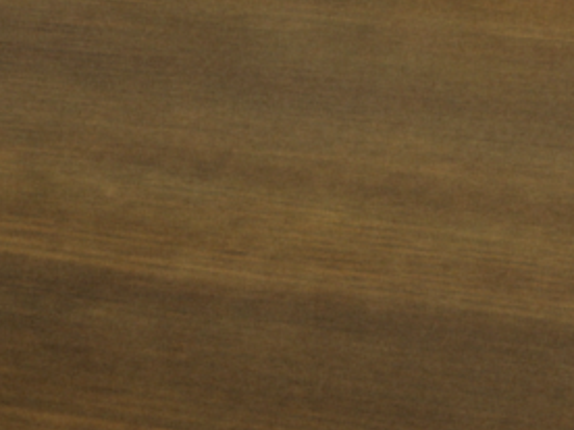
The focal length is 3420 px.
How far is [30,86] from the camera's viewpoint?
85.5cm

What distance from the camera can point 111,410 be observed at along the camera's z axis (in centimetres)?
74.1

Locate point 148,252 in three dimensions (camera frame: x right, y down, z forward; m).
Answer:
(-0.032, 0.009, 0.790)

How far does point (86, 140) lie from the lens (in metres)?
0.832

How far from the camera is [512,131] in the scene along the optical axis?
82.0 centimetres

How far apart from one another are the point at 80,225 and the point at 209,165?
0.122 feet

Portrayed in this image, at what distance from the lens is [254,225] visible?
0.796 meters

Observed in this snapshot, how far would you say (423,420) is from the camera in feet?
2.392

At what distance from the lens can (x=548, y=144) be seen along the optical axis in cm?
81.5

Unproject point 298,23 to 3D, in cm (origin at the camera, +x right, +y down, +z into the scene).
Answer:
(0.3, -4.9, 87.0)

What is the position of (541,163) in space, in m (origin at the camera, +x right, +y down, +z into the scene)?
(0.060, -0.012, 0.808)

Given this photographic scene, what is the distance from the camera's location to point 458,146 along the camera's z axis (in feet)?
2.680

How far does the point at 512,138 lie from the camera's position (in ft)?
2.684

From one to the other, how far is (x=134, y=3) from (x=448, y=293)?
0.157m
